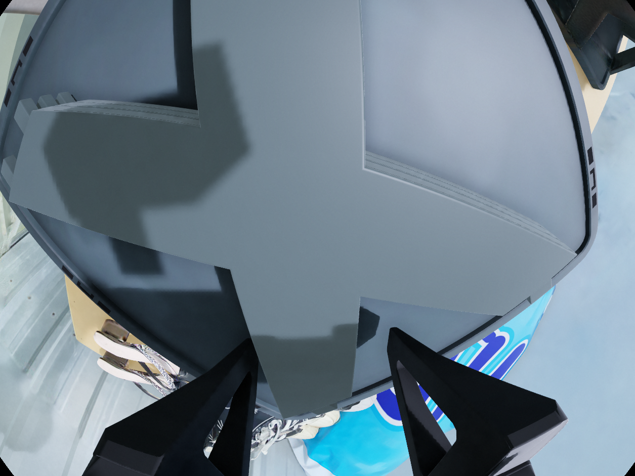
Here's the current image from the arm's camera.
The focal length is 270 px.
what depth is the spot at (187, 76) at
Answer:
64mm.
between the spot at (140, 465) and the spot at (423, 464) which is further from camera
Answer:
Probably the spot at (423, 464).
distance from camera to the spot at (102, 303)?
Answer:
Around 104mm.
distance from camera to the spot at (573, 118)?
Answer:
It's 68mm away.
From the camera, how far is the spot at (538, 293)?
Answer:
Estimated at 77mm.
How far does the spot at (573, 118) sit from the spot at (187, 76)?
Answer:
Just about 148mm.
